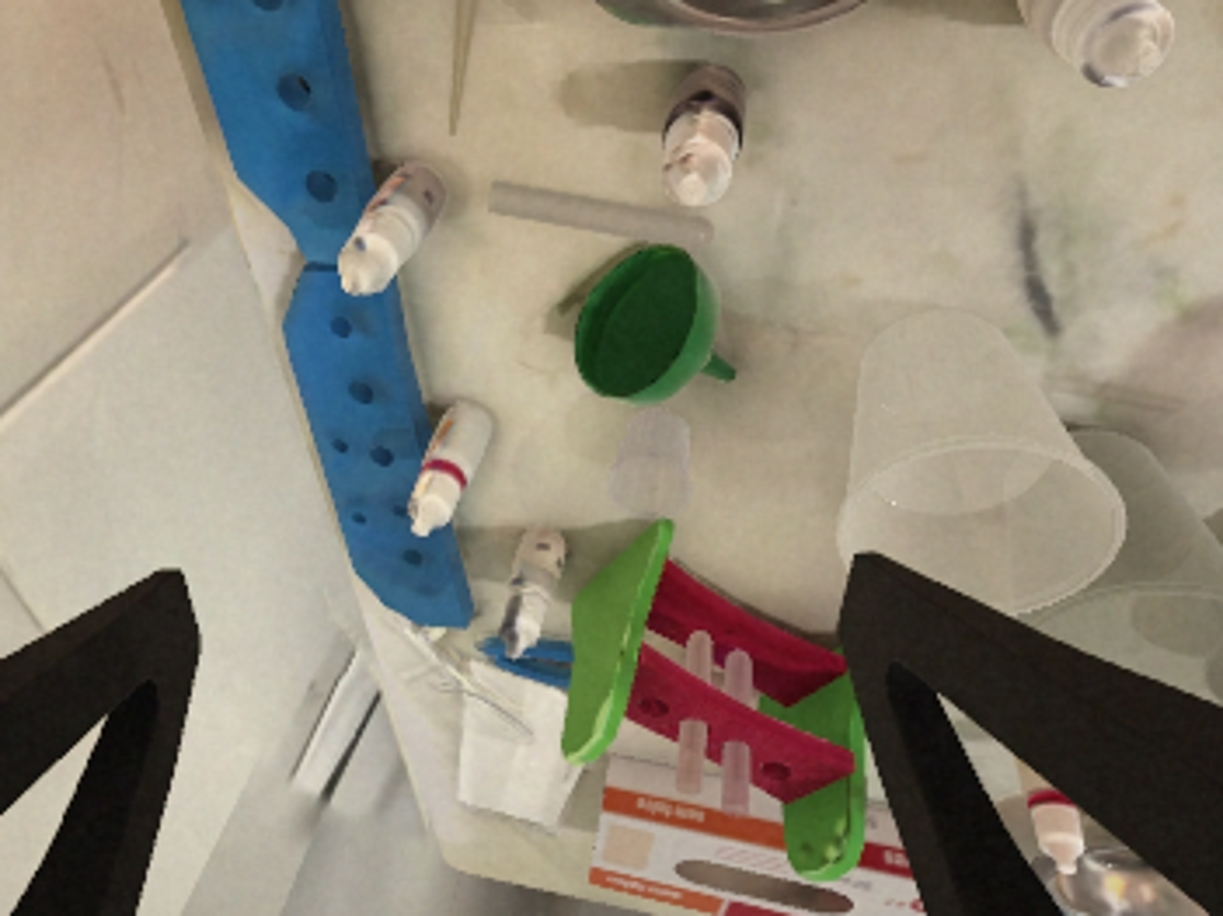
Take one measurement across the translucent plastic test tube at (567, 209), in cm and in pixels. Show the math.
Real span ≈ 7.6 cm
Opposite edges: (488, 195), (713, 236)
Span in pixels = √((713 − 488)² + (236 − 195)²) = 229 px
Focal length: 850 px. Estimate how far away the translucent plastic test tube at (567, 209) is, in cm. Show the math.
Distance from the camera = focal length × real span / span in pixels = 850 × 7.6 / 229 = 28.2 cm
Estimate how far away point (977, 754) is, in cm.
43.3
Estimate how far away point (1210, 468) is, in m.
0.30
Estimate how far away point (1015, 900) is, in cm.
9.0
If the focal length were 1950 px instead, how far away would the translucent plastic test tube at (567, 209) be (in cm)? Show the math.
Distance from the camera = focal length × real span / span in pixels = 1950 × 7.6 / 229 = 64.7 cm
